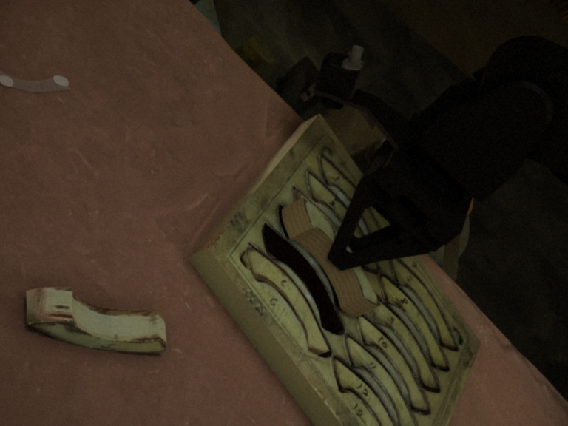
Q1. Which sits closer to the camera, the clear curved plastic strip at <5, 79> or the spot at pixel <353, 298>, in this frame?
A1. the clear curved plastic strip at <5, 79>

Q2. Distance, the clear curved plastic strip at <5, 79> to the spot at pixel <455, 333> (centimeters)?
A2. around 43.3 centimeters

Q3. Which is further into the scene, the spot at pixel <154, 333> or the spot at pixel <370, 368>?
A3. the spot at pixel <370, 368>

